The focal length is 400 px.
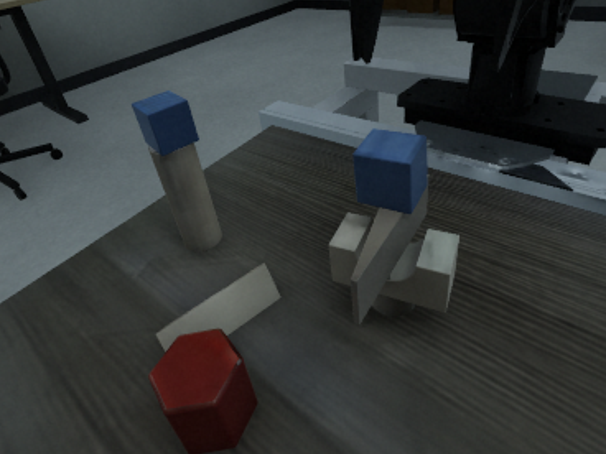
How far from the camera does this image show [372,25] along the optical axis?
221 millimetres

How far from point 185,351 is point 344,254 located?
9.2 cm

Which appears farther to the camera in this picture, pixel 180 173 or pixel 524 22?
pixel 524 22

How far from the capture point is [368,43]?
221 millimetres

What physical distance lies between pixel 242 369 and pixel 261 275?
0.245 ft

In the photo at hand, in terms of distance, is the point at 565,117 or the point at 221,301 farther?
the point at 565,117

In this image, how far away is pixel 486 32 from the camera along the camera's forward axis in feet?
1.08

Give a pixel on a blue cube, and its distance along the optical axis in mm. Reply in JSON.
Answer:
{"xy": [396, 183], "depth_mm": 193}

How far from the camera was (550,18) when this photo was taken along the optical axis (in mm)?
303

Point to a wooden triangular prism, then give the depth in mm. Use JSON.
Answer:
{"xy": [247, 303], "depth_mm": 257}

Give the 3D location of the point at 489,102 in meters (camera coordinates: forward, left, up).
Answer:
(0.375, -0.178, 0.120)

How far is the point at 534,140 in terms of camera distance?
0.37 meters

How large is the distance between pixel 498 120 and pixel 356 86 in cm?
31.1

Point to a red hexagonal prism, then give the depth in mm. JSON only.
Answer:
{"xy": [219, 385], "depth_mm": 184}

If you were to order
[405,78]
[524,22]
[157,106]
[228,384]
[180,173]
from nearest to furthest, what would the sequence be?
1. [228,384]
2. [157,106]
3. [180,173]
4. [524,22]
5. [405,78]

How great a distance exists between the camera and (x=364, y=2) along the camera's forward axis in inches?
8.10

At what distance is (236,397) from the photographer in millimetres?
194

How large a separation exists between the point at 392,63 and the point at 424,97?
20.7 cm

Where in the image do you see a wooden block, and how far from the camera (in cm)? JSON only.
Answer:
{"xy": [412, 277], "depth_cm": 20.4}

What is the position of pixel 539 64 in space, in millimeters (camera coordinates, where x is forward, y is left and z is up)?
(354, -215, 149)

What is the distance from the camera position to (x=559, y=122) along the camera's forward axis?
356 mm
